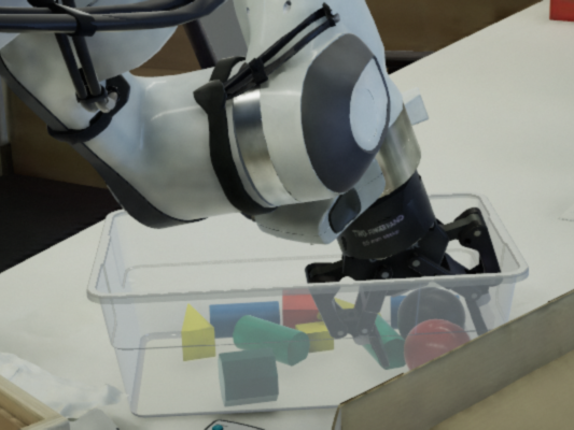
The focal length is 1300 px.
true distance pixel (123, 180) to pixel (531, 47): 59.7 in.
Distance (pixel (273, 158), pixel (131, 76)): 4.1 in.
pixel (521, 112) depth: 71.8 in.
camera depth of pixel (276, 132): 30.5 in.
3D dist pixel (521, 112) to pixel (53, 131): 46.0 in.
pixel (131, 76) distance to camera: 31.5 in.
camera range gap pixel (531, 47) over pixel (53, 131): 57.4 in.
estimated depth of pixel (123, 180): 32.0 in.
